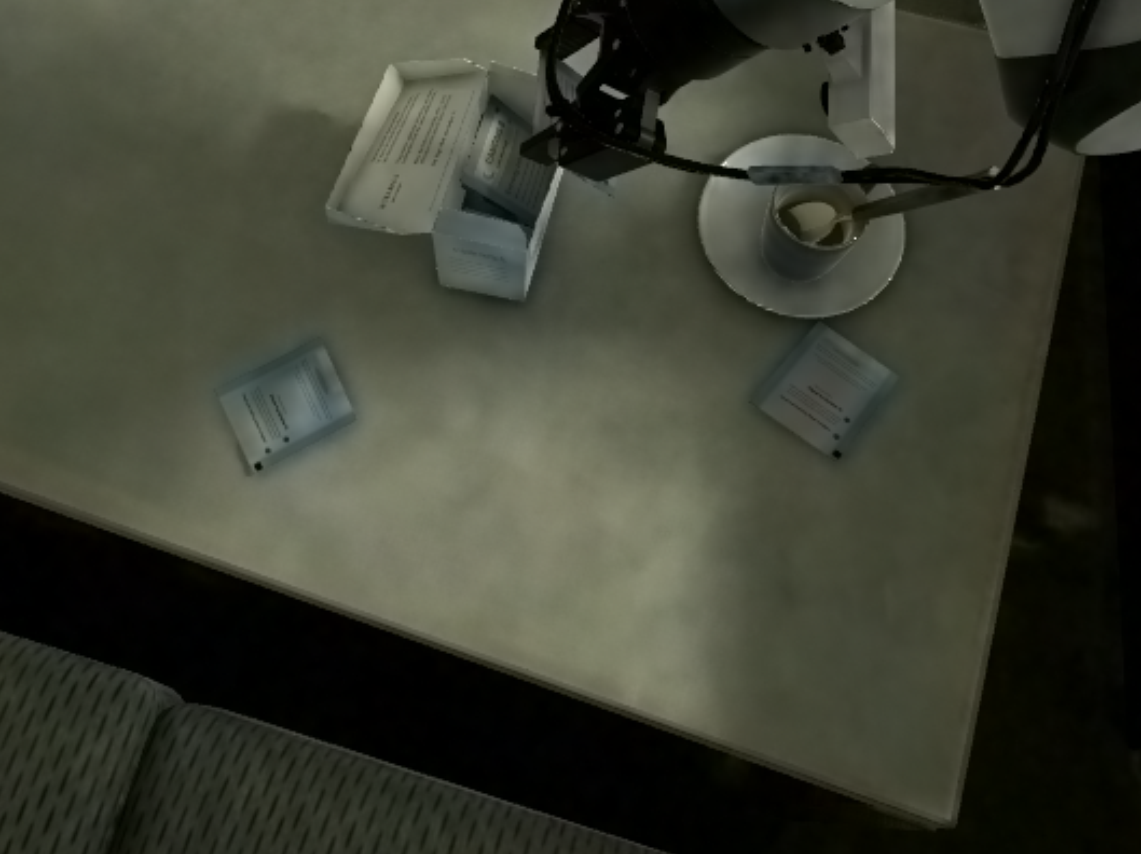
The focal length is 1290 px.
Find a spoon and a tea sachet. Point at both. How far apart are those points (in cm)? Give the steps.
Spoon: pixel (814, 225), depth ≈ 86.8 cm
Tea sachet: pixel (272, 428), depth ≈ 88.4 cm
Offset across the image ≈ 39.1 cm
Depth offset = 88.4 - 86.8 = 1.6 cm
Straight-line distance = sqrt(offset across the image^2 + depth offset^2) = sqrt(39.1^2 + 1.6^2) = 39.1 cm
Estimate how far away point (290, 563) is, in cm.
85.5
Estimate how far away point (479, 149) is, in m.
0.90
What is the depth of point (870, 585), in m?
0.82
